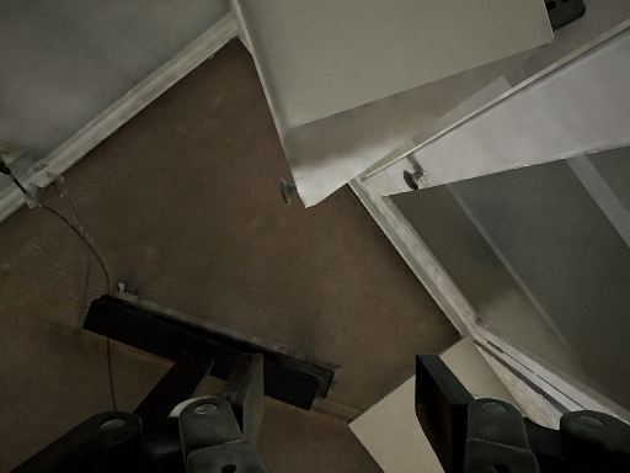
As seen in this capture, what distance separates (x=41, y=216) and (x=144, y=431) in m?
1.215

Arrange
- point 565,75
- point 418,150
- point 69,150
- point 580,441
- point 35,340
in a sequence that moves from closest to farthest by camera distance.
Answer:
point 580,441 → point 565,75 → point 418,150 → point 69,150 → point 35,340

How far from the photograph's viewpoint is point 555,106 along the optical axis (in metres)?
0.234

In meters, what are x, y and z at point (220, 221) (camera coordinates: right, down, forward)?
(-0.258, -0.042, 1.092)

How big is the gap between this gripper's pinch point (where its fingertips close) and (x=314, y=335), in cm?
100.0

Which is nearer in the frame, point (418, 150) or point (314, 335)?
point (418, 150)

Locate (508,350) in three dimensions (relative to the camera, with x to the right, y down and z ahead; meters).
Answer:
(0.403, 0.236, 0.829)

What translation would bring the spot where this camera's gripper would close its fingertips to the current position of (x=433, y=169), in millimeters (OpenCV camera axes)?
(136, -132, 342)

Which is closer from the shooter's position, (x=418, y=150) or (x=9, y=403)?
(x=418, y=150)

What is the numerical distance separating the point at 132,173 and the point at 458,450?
44.68 inches

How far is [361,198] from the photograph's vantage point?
1.086 metres

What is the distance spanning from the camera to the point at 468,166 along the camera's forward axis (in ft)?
1.297

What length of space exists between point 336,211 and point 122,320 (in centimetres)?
60.4

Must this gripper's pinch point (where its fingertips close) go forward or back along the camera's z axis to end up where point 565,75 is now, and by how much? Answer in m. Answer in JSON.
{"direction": "forward", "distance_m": 0.070}

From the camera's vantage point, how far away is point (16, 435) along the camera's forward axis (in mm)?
1117

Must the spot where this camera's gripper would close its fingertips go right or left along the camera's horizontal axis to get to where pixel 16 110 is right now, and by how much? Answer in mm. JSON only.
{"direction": "left", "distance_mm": 596}

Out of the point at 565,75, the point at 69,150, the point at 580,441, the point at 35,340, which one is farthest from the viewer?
the point at 35,340

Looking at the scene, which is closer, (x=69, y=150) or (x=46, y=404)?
(x=69, y=150)

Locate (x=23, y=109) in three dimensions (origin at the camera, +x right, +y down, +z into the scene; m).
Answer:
(-0.582, -0.255, 0.797)

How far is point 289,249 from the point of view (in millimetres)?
1101

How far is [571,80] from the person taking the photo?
0.211 meters

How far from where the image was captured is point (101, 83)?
0.893 m

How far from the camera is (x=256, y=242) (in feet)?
3.601

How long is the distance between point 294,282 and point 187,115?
1.764ft

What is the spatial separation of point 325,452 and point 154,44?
1.145m

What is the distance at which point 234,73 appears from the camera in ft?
3.505

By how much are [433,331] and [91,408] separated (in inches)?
38.69
